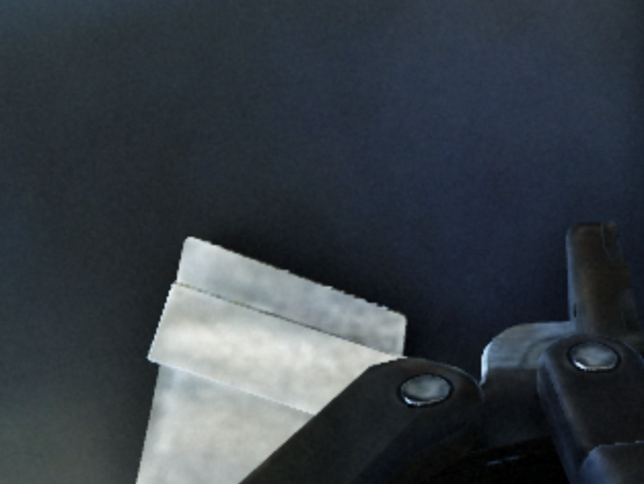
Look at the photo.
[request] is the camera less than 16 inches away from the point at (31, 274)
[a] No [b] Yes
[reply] [b]
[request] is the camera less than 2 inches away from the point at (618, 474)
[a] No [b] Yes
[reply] [a]
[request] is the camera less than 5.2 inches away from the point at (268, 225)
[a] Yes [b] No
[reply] [b]
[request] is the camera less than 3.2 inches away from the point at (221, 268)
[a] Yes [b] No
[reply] [b]
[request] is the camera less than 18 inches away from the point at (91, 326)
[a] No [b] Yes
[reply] [b]
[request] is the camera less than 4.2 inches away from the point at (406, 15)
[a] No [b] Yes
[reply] [a]
